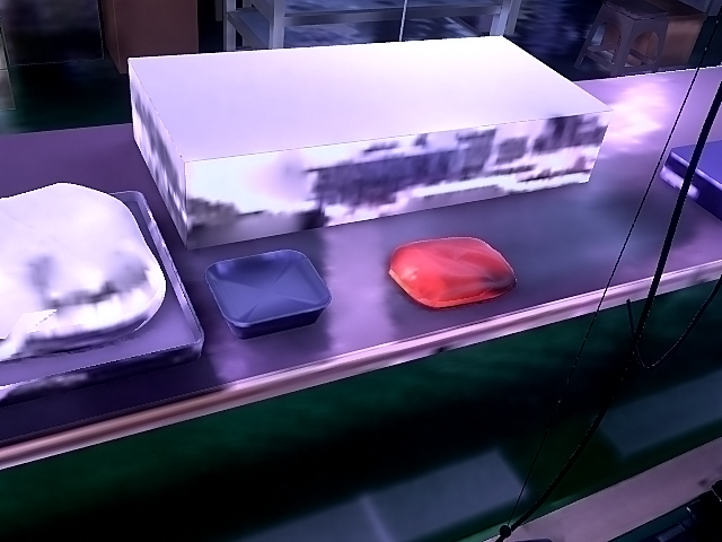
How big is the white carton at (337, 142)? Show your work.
Physical size ≈ 54.2 cm
Edge pixels: (142, 155), (607, 126)
Size in the image = √((607 − 142)² + (155 − 126)²) = 466 px
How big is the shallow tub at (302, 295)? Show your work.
Physical size ≈ 10.0 cm
Edge pixels: (216, 304), (322, 279)
Size in the image = √((322 − 216)² + (304 − 279)²) = 109 px
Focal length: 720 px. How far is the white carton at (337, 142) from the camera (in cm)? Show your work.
Distance = focal length × physical size / size in the image = 720 × 54.2 / 466 = 83.7 cm
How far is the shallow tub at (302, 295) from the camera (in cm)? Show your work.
Distance = focal length × physical size / size in the image = 720 × 10.0 / 109 = 66.1 cm
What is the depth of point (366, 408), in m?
1.256
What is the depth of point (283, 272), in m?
0.676
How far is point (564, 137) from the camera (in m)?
0.859
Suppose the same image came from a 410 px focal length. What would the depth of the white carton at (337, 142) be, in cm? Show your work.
Distance = focal length × physical size / size in the image = 410 × 54.2 / 466 = 47.7 cm
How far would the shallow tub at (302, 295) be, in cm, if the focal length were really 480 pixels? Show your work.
Distance = focal length × physical size / size in the image = 480 × 10.0 / 109 = 44.0 cm
